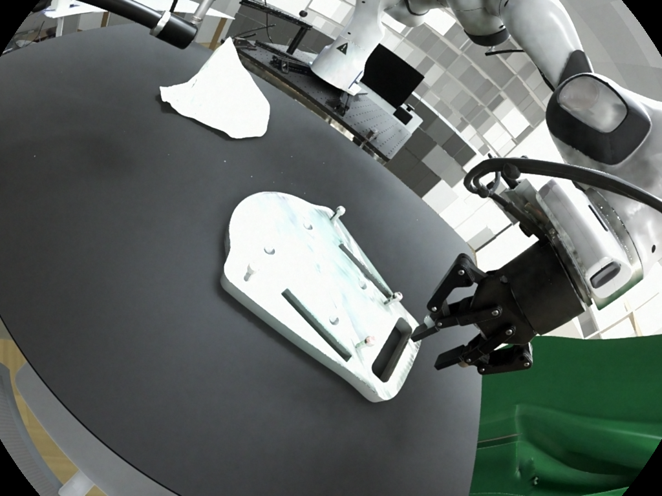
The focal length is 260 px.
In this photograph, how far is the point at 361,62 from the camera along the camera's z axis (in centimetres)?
63.3

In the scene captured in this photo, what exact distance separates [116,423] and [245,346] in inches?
5.48

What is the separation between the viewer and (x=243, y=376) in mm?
204

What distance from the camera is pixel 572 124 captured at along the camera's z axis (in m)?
0.127

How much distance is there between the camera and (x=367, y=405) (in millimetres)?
247

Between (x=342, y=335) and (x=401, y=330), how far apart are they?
0.372ft

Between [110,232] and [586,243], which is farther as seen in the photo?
[110,232]

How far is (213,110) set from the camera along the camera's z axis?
356mm

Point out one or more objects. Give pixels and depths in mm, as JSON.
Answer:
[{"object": "whitish plate", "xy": [293, 280], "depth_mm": 266}]

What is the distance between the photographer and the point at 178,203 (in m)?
0.261

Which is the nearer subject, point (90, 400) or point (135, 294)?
point (90, 400)

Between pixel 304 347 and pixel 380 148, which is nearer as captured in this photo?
pixel 304 347

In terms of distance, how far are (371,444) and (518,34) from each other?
541mm

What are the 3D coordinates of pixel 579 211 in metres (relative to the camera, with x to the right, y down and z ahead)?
(0.136, -0.020, 0.098)

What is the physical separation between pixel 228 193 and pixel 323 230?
0.428ft

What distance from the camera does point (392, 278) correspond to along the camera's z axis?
0.391m

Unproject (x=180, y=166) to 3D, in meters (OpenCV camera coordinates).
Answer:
(-0.193, -0.104, 0.289)

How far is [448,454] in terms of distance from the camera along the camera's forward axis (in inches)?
9.94
